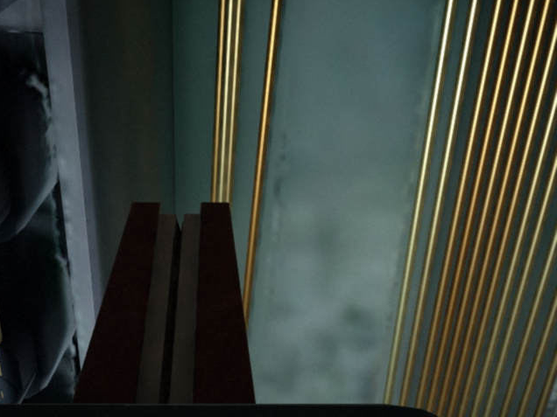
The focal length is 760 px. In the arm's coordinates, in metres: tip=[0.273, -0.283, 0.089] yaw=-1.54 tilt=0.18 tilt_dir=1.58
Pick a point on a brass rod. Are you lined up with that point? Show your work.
Brass rod: pixel (542, 209)
Going straight down, the gripper lands at: (268, 47)
Offset right in the image ≈ 0.068 m
Offset up in the image ≈ -0.036 m
Image right, in the arm's axes = (cos(yaw), sin(yaw)) = (cos(-1.54), sin(-1.54)) = (0.031, -1.000)
Image up, in the arm's axes = (-sin(yaw), cos(yaw)) = (1.000, 0.031)
Move = offset right × image right + offset up × image up = 0.068 × (0.031, -1.000) + (-0.036) × (1.000, 0.031) = (-0.034, -0.069) m
Goal = tip + move = (0.273, -0.283) + (-0.034, -0.069) = (0.239, -0.352) m
Distance to move = √((-0.034)² + (-0.069)²) = 0.077 m
Lined up (within 0.02 m)? 0.077 ≥ 0.02, so no
